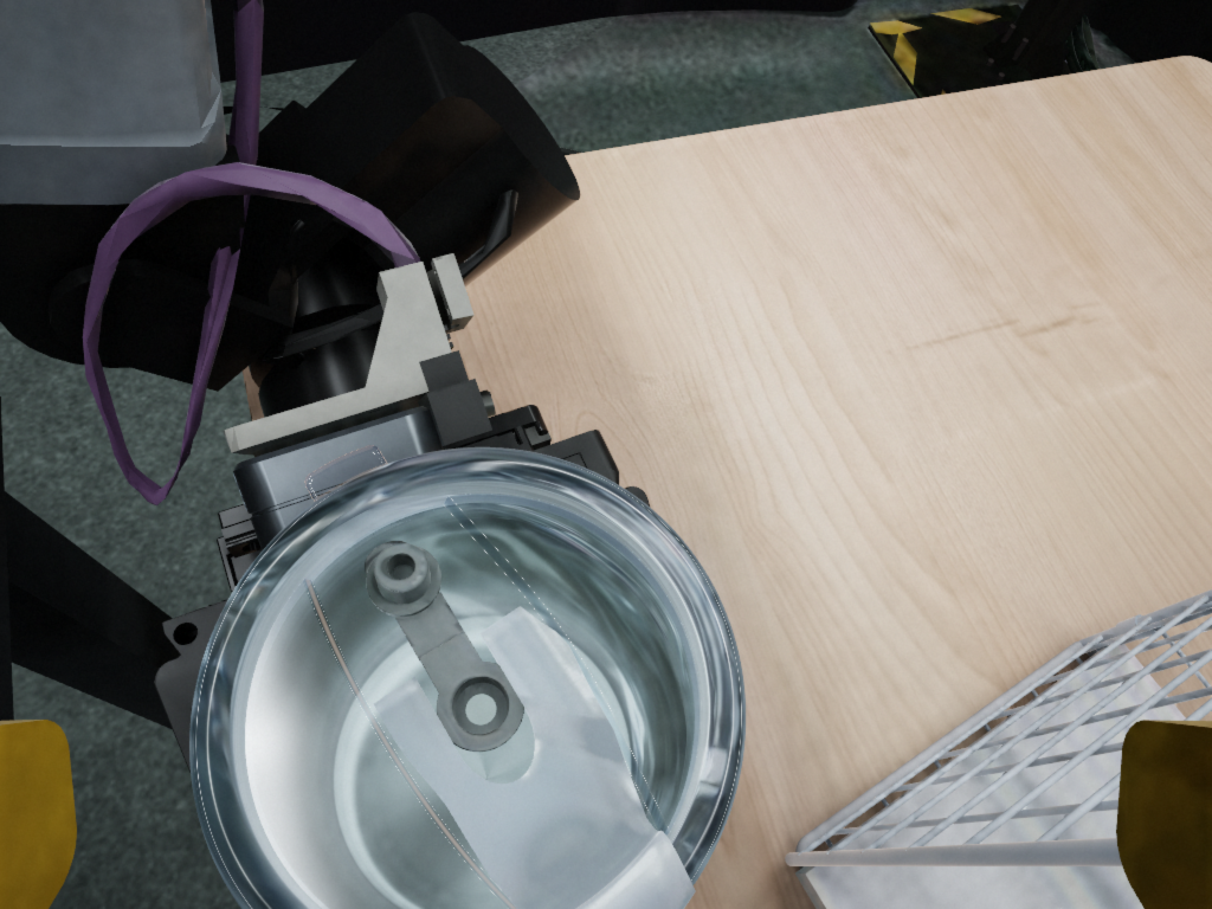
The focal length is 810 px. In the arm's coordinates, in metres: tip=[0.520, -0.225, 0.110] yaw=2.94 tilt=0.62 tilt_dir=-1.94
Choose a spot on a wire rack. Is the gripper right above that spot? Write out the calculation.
Wire rack: pixel (1148, 624)
Where the gripper would land: (557, 810)
Error right in the image ≈ 0.215 m
Error up in the image ≈ 0.067 m
Image right, in the arm's axes = (cos(yaw), sin(yaw)) = (cos(2.94), sin(2.94)) = (-0.980, 0.200)
Image up, in the arm's axes = (-sin(yaw), cos(yaw)) = (-0.200, -0.980)
Move = error right × image right + error up × image up = 0.215 × (-0.980, 0.200) + 0.067 × (-0.200, -0.980) = (-0.224, -0.023) m
Target = tip + move = (0.520, -0.225) + (-0.224, -0.023) = (0.296, -0.248) m
Length of the move = √((-0.224)² + (-0.023)²) = 0.225 m
Lined up (within 0.02 m)? 0.225 ≥ 0.02, so no
